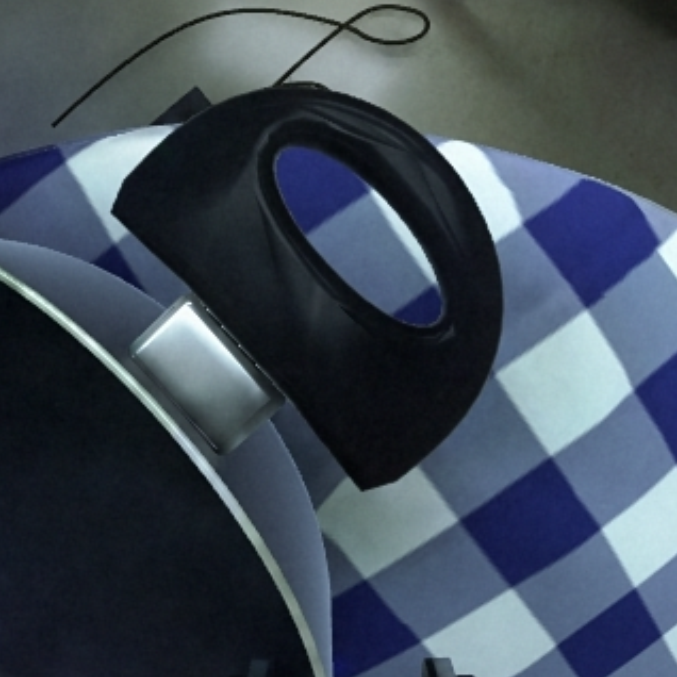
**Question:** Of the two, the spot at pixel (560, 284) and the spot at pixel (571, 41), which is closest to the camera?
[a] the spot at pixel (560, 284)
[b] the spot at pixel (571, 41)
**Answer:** [a] the spot at pixel (560, 284)

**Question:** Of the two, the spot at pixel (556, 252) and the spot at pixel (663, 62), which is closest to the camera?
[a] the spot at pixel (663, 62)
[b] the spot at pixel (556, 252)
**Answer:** [b] the spot at pixel (556, 252)

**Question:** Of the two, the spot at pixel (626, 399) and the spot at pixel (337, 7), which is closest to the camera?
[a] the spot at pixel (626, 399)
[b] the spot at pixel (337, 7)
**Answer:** [a] the spot at pixel (626, 399)

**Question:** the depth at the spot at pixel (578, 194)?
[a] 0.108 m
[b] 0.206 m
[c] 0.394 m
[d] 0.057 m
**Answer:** [b] 0.206 m

